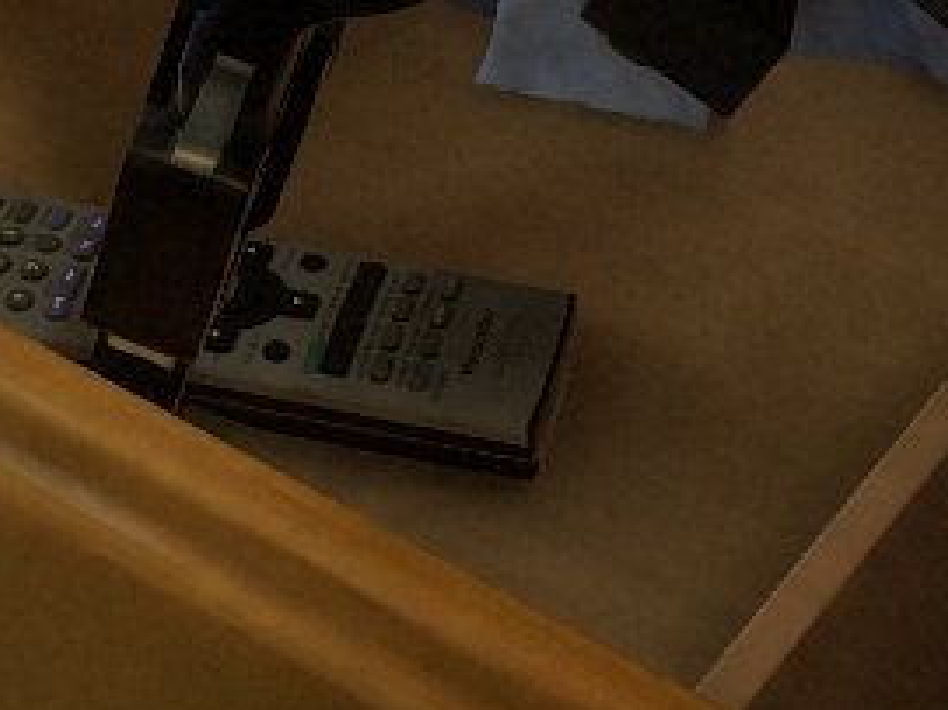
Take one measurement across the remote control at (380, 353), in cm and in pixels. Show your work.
True size ~ 4.8 cm
Endpoints: (362, 450), (398, 262)
Apparent size = sqrt((398 - 362)**2 + (450 - 262)**2) = 191 px
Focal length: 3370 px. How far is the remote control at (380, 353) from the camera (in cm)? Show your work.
Distance = focal length * true size / apparent size = 3370 * 4.8 / 191 = 84.7 cm
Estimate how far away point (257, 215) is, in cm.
73.1
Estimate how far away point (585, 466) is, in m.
0.794
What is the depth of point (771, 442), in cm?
80.4
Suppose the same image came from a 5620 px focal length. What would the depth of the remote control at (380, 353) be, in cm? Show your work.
Distance = focal length * true size / apparent size = 5620 * 4.8 / 191 = 141.2 cm
